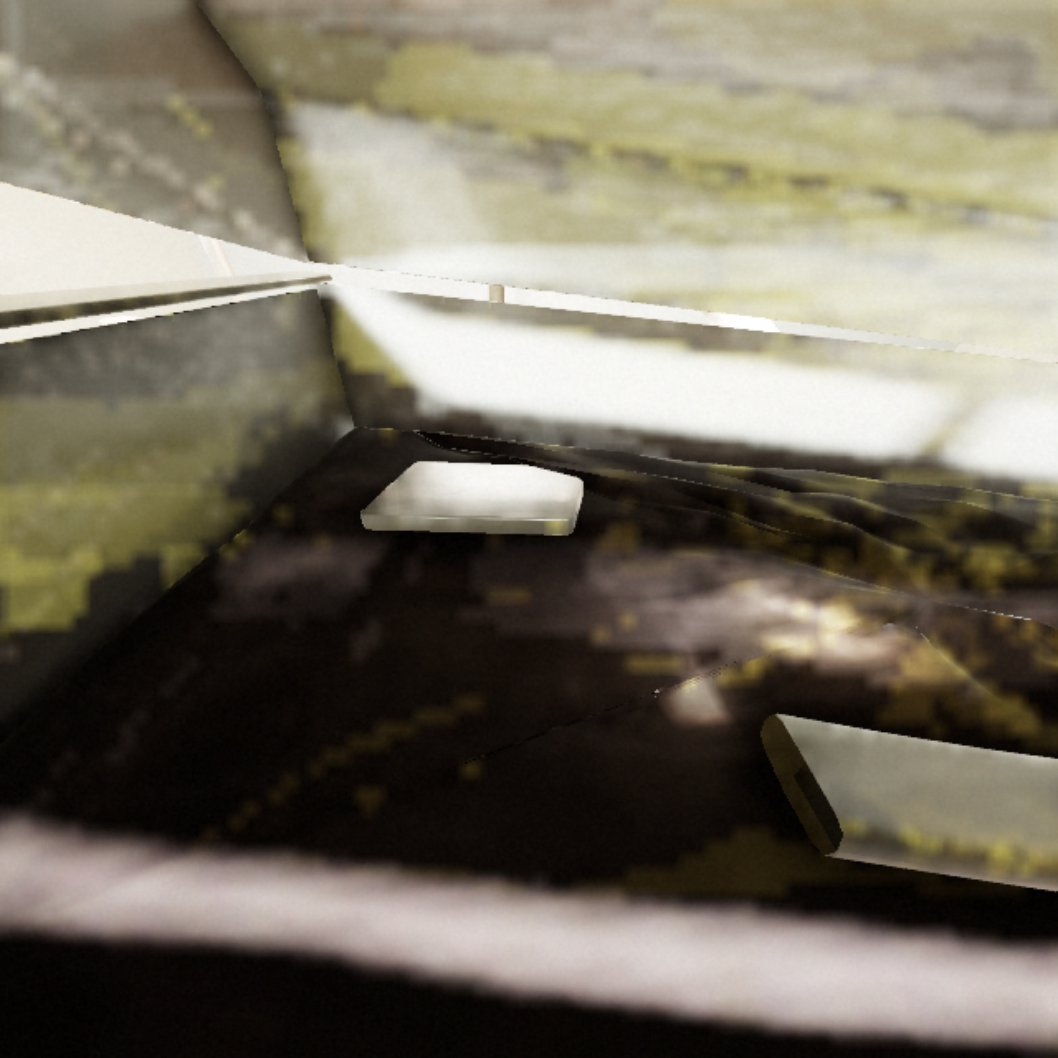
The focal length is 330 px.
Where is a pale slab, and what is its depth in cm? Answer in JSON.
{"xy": [437, 500], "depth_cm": 10.0}
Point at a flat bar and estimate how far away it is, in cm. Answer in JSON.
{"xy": [944, 792], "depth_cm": 5.1}
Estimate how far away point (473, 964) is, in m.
0.045
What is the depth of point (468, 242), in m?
0.120
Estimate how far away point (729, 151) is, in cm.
10.2
